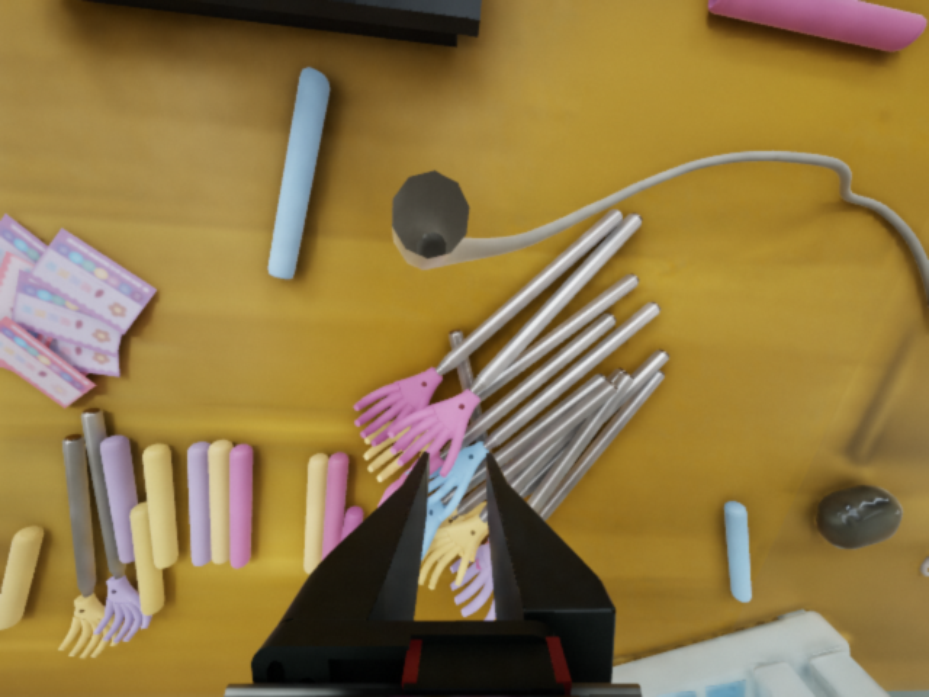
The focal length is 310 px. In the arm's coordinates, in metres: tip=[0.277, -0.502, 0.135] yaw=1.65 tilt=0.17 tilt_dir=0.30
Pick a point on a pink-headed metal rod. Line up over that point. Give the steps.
Pink-headed metal rod: pixel (421, 391)
Spot straight below the gripper: (457, 433)
Offset right in the picture ~ -0.022 m
Offset up in the picture ~ 0.023 m
Picture right, in the arm's axes = (cos(yaw), sin(yaw)) = (cos(1.65), sin(1.65)) = (-0.079, 0.997)
Picture up, in the arm's axes = (-sin(yaw), cos(yaw)) = (-0.997, -0.079)
Move = offset right * picture right + offset up * picture up = -0.022 * (-0.079, 0.997) + 0.023 * (-0.997, -0.079) = (-0.021, -0.024) m
New position = tip + move = (0.277, -0.502) + (-0.021, -0.024) = (0.256, -0.526) m
Length of the move = sqrt((-0.021)**2 + (-0.024)**2) = 0.032 m
Lined up already (within 0.02 m)? 0.032 >= 0.02, so no
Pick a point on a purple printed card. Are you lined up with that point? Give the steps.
Purple printed card: pixel (73, 279)
Spot straight below the gripper: (457, 433)
Offset right in the picture ~ -0.218 m
Offset up in the picture ~ 0.089 m
Picture right, in the arm's axes = (cos(yaw), sin(yaw)) = (cos(1.65), sin(1.65)) = (-0.079, 0.997)
Picture up, in the arm's axes = (-sin(yaw), cos(yaw)) = (-0.997, -0.079)
Move = offset right * picture right + offset up * picture up = -0.218 * (-0.079, 0.997) + 0.089 * (-0.997, -0.079) = (-0.072, -0.224) m
New position = tip + move = (0.277, -0.502) + (-0.072, -0.224) = (0.205, -0.726) m
Length of the move = sqrt((-0.072)**2 + (-0.224)**2) = 0.235 m
Lined up (within 0.02 m)? 0.235 >= 0.02, so no
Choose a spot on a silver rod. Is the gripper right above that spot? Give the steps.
Silver rod: pixel (574, 350)
Spot straight below the gripper: (457, 433)
Offset right in the picture ~ 0.073 m
Offset up in the picture ~ 0.045 m
Picture right, in the arm's axes = (cos(yaw), sin(yaw)) = (cos(1.65), sin(1.65)) = (-0.079, 0.997)
Picture up, in the arm's axes = (-sin(yaw), cos(yaw)) = (-0.997, -0.079)
Move = offset right * picture right + offset up * picture up = 0.073 * (-0.079, 0.997) + 0.045 * (-0.997, -0.079) = (-0.051, 0.069) m
New position = tip + move = (0.277, -0.502) + (-0.051, 0.069) = (0.226, -0.433) m
Length of the move = sqrt((-0.051)**2 + 0.069**2) = 0.086 m
Lined up (within 0.02 m)? 0.086 >= 0.02, so no
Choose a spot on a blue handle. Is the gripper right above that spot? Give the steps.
Blue handle: pixel (735, 565)
Spot straight below the gripper: (457, 433)
Offset right in the picture ~ 0.228 m
Offset up in the picture ~ -0.141 m
Picture right, in the arm's axes = (cos(yaw), sin(yaw)) = (cos(1.65), sin(1.65)) = (-0.079, 0.997)
Picture up, in the arm's axes = (-sin(yaw), cos(yaw)) = (-0.997, -0.079)
Move = offset right * picture right + offset up * picture up = 0.228 * (-0.079, 0.997) + (-0.141) * (-0.997, -0.079) = (0.123, 0.238) m
New position = tip + move = (0.277, -0.502) + (0.123, 0.238) = (0.400, -0.264) m
Length of the move = sqrt(0.123**2 + 0.238**2) = 0.268 m
Lined up (within 0.02 m)? 0.268 >= 0.02, so no
